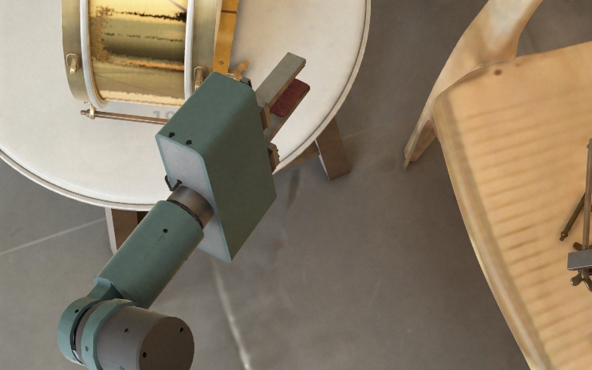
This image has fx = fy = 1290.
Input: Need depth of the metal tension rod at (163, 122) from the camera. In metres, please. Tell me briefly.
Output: Roughly 1.33m.
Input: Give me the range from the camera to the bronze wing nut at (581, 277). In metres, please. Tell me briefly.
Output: Close to 1.29m.
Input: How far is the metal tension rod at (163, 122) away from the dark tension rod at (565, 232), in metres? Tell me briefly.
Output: Best guess: 0.49m.
